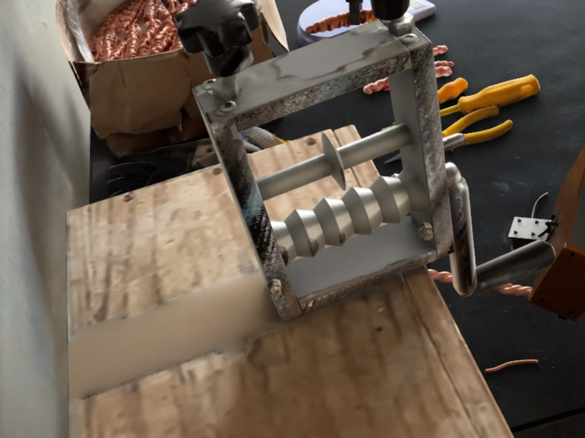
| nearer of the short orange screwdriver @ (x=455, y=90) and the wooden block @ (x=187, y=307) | wooden block |
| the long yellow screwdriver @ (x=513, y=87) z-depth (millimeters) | 1060 |
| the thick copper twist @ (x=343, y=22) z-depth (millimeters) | 1202 |
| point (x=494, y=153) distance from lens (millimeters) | 1012 |
